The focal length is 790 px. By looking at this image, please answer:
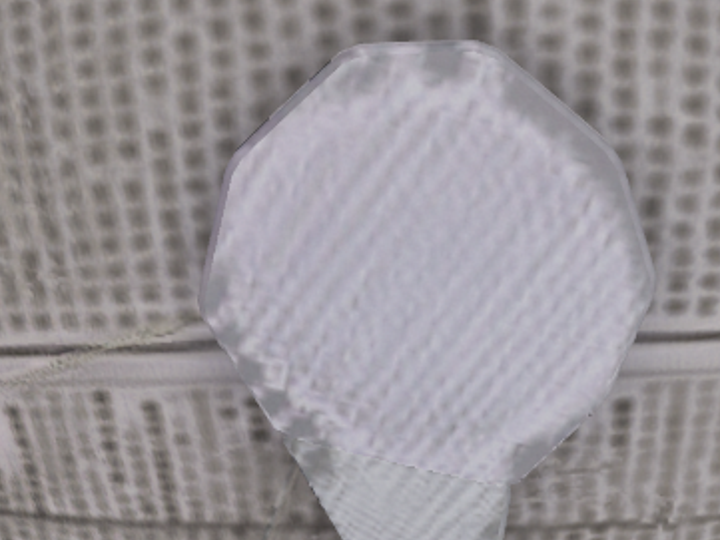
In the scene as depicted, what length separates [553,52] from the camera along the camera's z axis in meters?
0.080

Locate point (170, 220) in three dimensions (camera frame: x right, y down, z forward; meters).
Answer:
(-0.023, -0.006, 0.092)

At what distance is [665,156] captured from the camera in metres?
0.082

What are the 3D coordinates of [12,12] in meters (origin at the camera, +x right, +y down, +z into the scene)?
(-0.041, -0.030, 0.084)

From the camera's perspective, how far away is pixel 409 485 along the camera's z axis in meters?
0.095

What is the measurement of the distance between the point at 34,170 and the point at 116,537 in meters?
0.055

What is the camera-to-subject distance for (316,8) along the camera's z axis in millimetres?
82

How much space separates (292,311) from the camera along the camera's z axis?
8.7 centimetres

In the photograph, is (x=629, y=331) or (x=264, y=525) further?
(x=264, y=525)

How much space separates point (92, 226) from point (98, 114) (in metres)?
0.014

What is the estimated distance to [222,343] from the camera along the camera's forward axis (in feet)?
0.295

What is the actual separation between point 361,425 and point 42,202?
1.89 inches

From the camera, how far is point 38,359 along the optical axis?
10.1 cm

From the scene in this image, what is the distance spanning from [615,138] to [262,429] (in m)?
0.058

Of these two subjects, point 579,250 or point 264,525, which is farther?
point 264,525

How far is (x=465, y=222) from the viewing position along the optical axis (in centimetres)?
8.2
